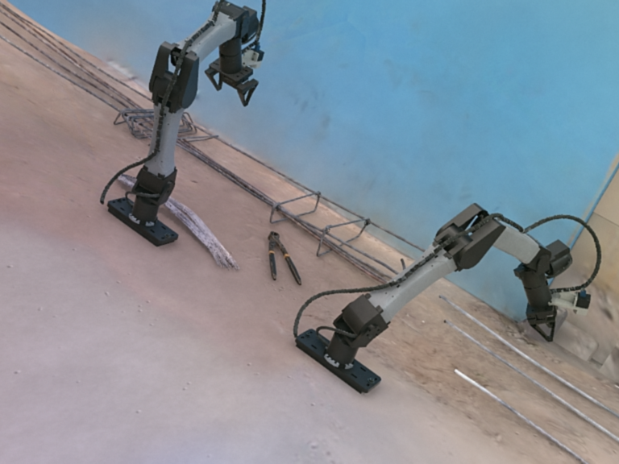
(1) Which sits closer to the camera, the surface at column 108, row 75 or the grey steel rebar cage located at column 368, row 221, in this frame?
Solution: the grey steel rebar cage located at column 368, row 221
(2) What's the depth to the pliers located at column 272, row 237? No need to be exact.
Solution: approximately 2.1 m
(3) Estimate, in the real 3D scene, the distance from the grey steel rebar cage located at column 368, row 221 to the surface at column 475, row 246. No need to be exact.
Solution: approximately 0.7 m
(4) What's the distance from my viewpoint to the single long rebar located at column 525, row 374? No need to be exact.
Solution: approximately 1.9 m
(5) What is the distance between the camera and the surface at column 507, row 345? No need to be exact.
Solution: approximately 2.0 m
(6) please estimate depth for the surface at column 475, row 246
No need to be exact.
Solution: approximately 1.6 m
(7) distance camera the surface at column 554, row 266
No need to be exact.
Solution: approximately 1.9 m
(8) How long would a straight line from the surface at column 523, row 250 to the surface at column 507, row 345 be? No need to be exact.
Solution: approximately 0.4 m
